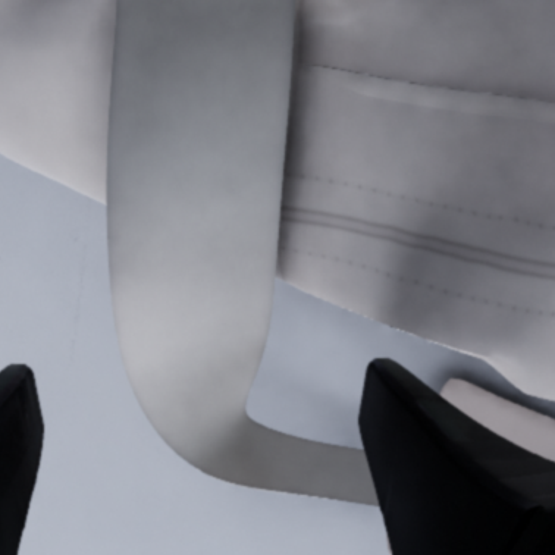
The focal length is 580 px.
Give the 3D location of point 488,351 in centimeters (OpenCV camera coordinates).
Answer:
(4.9, 1.7, 12.8)

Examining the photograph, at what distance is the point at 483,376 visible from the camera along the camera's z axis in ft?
0.663

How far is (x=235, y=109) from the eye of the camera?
11.8 centimetres

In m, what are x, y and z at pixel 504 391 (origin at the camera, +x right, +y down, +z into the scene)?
(0.084, 0.041, 0.199)

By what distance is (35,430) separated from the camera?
109mm

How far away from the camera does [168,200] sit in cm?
12.2

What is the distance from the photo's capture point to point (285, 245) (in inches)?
5.56

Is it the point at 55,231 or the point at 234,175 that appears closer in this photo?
the point at 234,175

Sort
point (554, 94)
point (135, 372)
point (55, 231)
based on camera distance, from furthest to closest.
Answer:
point (55, 231), point (135, 372), point (554, 94)

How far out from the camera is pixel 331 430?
0.737 feet

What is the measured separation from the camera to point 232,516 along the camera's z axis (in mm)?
241

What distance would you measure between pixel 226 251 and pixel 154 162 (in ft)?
0.083

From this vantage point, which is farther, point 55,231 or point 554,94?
point 55,231

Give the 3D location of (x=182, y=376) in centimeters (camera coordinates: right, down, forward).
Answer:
(-2.4, 2.5, 14.4)

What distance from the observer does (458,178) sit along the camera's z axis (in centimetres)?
12.6

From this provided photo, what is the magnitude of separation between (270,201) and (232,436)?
9.0 cm

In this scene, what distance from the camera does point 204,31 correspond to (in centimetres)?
11.4

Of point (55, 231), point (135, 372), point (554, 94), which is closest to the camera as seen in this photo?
point (554, 94)

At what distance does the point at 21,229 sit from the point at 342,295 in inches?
8.82

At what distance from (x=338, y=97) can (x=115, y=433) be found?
0.204 meters

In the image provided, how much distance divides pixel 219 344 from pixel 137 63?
0.225 feet

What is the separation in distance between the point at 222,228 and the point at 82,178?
2.21 inches
